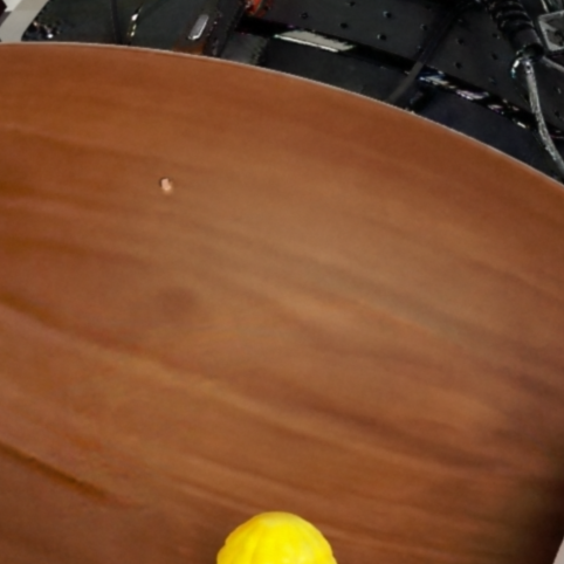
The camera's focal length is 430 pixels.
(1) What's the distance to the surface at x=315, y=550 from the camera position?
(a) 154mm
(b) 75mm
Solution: (b)
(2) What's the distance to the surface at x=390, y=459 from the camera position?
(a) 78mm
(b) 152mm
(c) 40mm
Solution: (b)
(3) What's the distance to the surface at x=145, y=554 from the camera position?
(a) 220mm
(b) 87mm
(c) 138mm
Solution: (c)
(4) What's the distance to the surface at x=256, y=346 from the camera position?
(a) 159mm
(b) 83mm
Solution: (a)
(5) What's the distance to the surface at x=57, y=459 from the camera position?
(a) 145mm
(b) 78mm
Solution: (a)
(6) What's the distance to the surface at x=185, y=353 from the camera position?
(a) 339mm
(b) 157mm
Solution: (b)
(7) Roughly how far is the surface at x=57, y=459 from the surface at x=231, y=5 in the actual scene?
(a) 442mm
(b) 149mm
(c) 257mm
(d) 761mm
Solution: (c)
